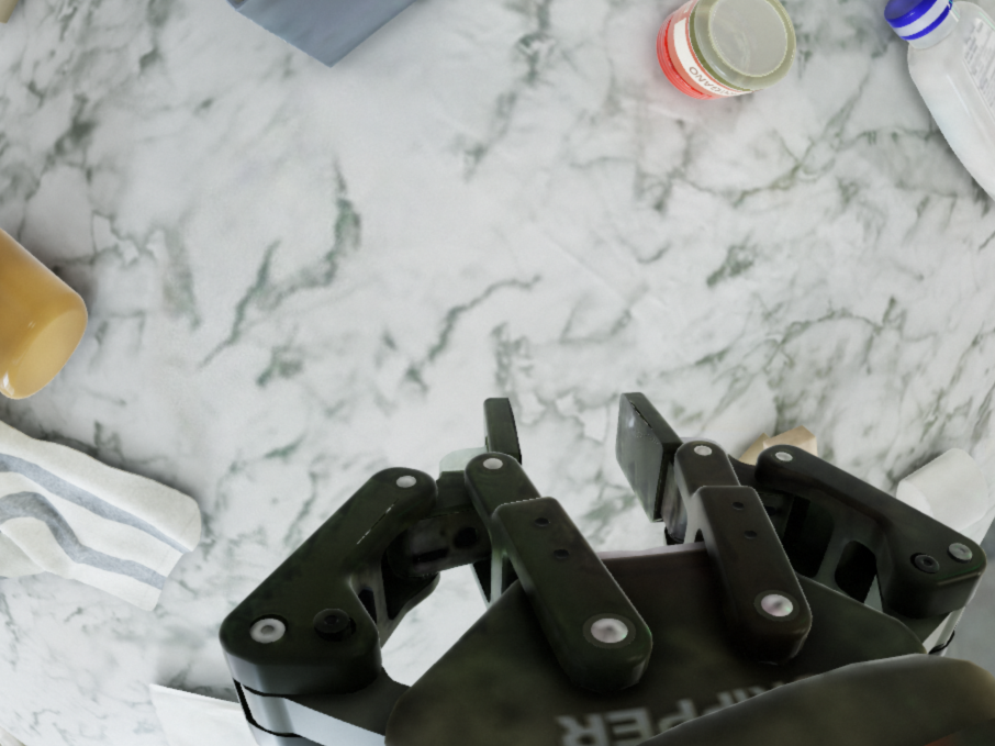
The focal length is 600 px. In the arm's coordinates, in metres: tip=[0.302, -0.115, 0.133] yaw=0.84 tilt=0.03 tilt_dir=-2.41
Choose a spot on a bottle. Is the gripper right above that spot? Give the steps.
Bottle: pixel (968, 44)
Where the gripper would land: (524, 328)
Error right in the picture ≈ 0.221 m
Error up in the picture ≈ 0.151 m
Picture right, in the arm's axes = (cos(yaw), sin(yaw)) = (cos(0.84), sin(0.84)) = (0.667, 0.745)
Picture up, in the arm's axes = (-sin(yaw), cos(yaw)) = (-0.745, 0.667)
Move = error right · picture right + error up · picture up = 0.221 · (0.667, 0.745) + 0.151 · (-0.745, 0.667) = (0.035, 0.265) m
Goal = tip + move = (0.302, -0.115) + (0.035, 0.265) = (0.337, 0.150) m
Length of the move = √(0.035² + 0.265²) = 0.267 m
Lined up (within 0.02 m)? 0.267 ≥ 0.02, so no
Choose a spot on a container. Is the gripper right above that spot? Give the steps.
Container: pixel (719, 30)
Where the gripper would land: (524, 328)
Error right in the picture ≈ 0.072 m
Error up in the picture ≈ 0.128 m
Picture right, in the arm's axes = (cos(yaw), sin(yaw)) = (cos(0.84), sin(0.84)) = (0.667, 0.745)
Picture up, in the arm's axes = (-sin(yaw), cos(yaw)) = (-0.745, 0.667)
Move = error right · picture right + error up · picture up = 0.072 · (0.667, 0.745) + 0.128 · (-0.745, 0.667) = (-0.047, 0.139) m
Goal = tip + move = (0.302, -0.115) + (-0.047, 0.139) = (0.255, 0.024) m
Length of the move = √((-0.047)² + 0.139²) = 0.147 m
Lined up (within 0.02 m)? 0.147 ≥ 0.02, so no
